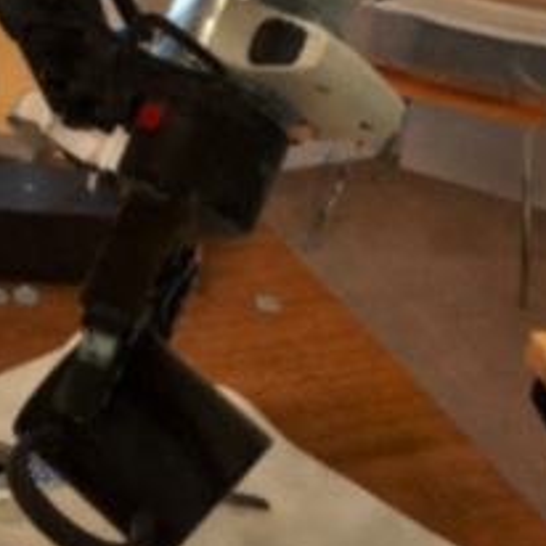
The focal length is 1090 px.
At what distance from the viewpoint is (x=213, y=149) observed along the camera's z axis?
20.15 inches

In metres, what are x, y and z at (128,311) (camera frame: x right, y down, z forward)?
(-0.061, 0.016, 0.459)

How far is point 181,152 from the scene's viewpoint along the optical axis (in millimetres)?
511

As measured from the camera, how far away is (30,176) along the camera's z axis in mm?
913

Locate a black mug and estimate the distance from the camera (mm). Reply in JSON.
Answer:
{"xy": [149, 414], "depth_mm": 484}

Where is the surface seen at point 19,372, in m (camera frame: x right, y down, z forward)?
(-0.182, 0.072, 0.779)

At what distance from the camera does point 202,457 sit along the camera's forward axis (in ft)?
1.58

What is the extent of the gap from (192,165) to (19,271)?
416mm

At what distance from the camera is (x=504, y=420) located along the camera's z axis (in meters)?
2.19

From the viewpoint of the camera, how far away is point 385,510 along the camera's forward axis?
0.70 metres

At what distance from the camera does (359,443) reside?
2.492 ft

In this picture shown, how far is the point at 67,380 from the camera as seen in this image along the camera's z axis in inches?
18.85
